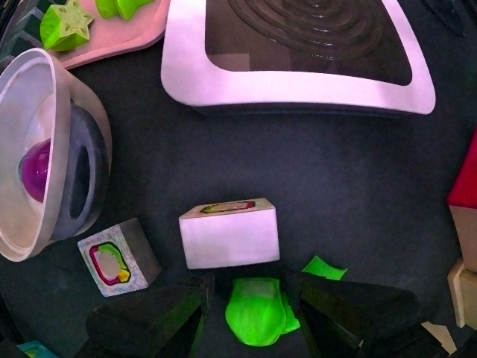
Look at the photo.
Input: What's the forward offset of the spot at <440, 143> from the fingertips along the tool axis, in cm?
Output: 0.8 cm in the pointing direction.
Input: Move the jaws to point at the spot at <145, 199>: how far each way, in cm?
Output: Roughly 6.1 cm to the left and 4.4 cm up.
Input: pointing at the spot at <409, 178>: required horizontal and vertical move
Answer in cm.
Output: You'd go 11.4 cm to the right and 5.7 cm up.
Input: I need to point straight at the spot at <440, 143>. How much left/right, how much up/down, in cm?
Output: Shift it 15.9 cm to the right and 8.6 cm up.
